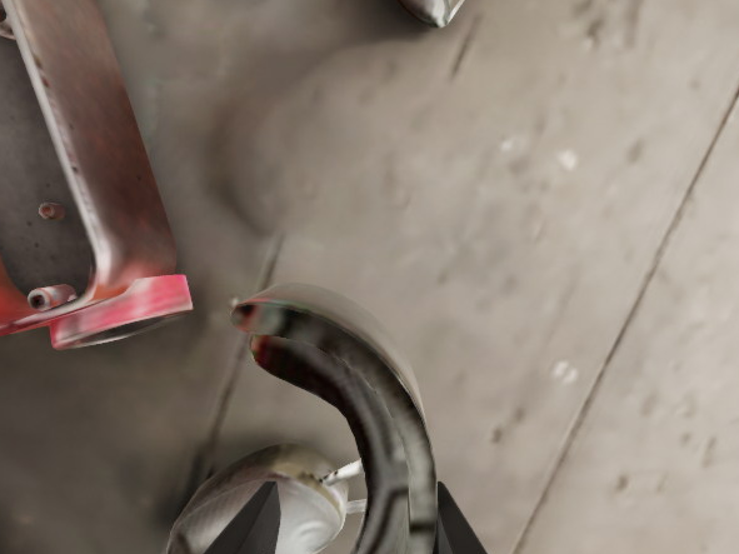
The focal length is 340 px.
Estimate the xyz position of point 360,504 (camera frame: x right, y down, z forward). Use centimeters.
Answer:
(-0.4, 11.1, 16.7)

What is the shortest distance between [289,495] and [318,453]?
0.085 ft

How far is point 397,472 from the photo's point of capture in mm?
86

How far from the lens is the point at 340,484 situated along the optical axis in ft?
0.57

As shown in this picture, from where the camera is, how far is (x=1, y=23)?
0.15m

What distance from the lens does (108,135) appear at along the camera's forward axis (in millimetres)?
147

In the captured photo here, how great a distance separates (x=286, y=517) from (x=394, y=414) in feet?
0.42

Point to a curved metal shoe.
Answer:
(379,373)

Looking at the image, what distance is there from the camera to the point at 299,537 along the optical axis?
0.16 m

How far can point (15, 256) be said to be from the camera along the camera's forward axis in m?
0.17

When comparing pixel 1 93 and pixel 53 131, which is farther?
pixel 1 93

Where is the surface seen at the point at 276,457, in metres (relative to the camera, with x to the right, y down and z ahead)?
(-0.046, 0.090, 0.172)

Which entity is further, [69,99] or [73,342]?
[73,342]

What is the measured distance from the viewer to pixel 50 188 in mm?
170

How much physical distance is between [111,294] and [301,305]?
0.11 m

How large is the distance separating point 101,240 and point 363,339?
0.386ft

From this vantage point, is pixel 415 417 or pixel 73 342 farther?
pixel 73 342

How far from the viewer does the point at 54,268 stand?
0.17 metres
